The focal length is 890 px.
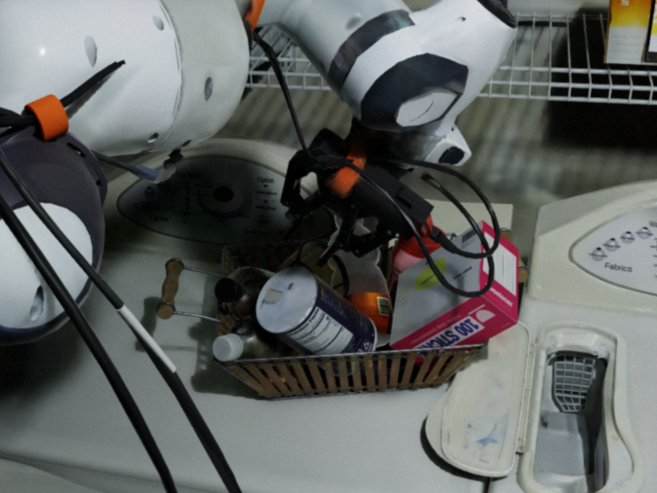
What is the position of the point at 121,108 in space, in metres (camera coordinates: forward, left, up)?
(0.526, 0.123, 0.082)

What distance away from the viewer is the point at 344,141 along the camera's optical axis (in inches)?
32.47

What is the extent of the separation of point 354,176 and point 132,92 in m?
0.319

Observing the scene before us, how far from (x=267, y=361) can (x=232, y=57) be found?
0.531 metres

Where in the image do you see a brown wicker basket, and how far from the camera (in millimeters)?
[255,380], 1072 millimeters

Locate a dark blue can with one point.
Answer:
(318, 328)

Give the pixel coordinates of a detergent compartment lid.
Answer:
(488, 433)

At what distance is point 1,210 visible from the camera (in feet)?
1.143

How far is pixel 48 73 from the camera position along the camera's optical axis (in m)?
0.493

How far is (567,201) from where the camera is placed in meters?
1.309

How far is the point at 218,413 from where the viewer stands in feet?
3.606

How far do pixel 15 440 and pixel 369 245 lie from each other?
49.7 cm

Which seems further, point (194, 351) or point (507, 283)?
point (194, 351)

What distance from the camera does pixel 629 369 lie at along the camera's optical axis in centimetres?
113.1

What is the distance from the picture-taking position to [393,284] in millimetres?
1193

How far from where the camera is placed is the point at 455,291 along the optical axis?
0.826 meters

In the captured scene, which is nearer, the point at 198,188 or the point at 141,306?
the point at 141,306

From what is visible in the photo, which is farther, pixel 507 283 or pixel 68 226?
pixel 507 283

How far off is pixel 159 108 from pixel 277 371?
65.2cm

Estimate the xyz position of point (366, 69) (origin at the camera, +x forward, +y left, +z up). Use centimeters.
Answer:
(72.3, -3.1, 14.4)
